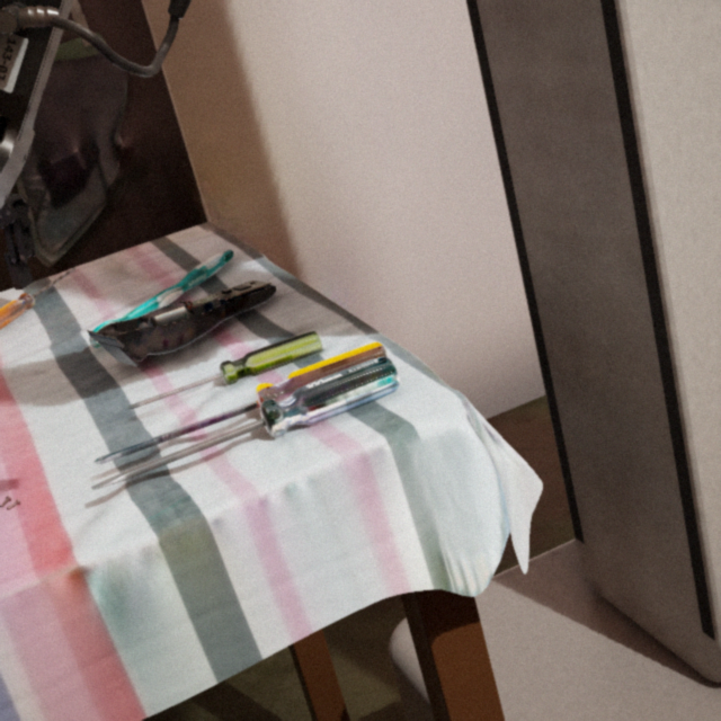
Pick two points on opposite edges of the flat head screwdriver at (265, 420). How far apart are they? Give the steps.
Real size ≈ 18.3 cm
Opposite edges: (92, 488), (397, 370)
Size in the image = √((397 − 92)² + (488 − 370)²) = 327 px
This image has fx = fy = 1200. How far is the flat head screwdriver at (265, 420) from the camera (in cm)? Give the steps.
Depth = focal length × real size ÷ size in the image = 1200 × 18.3 ÷ 327 = 67.2 cm
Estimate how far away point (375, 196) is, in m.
2.000
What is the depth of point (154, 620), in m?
0.613
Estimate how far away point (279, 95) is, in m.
1.895
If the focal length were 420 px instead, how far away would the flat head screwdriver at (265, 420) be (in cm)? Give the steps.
Depth = focal length × real size ÷ size in the image = 420 × 18.3 ÷ 327 = 23.5 cm
